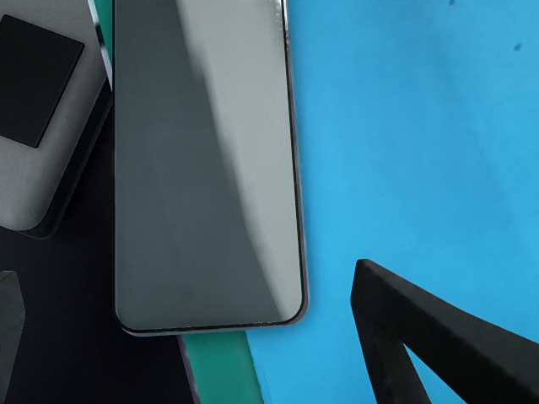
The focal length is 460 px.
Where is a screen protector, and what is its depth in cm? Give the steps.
Position in the image: (175, 200)
Edges: (112, 147), (294, 147)
Size in pixels = 294 - 112 = 182 px
True size ≈ 7.1 cm
Depth = focal length * true size / size in pixels = 460 * 7.1 / 182 = 17.9 cm
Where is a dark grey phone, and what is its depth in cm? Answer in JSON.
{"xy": [294, 120], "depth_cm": 18.8}
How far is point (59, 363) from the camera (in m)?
0.896
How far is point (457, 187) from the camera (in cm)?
19.6
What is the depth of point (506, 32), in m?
0.211
